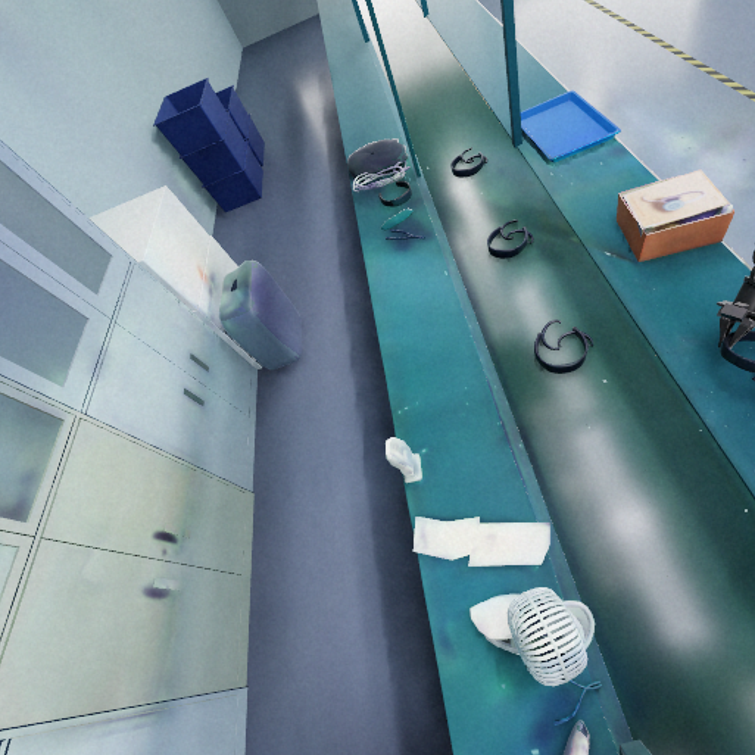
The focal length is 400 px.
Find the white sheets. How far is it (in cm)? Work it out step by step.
Location: (442, 537)
Edge pixels: (413, 541), (550, 541)
Size in pixels = 550 − 413 = 137 px
Real size ≈ 32.3 cm
Depth = focal length × real size / size in pixels = 400 × 32.3 / 137 = 94.3 cm
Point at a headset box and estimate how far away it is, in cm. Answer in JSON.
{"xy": [692, 187], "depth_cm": 117.6}
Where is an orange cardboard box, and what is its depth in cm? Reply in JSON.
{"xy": [713, 233], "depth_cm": 115.7}
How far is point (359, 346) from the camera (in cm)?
240.4
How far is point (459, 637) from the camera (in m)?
0.850
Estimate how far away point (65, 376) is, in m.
1.318
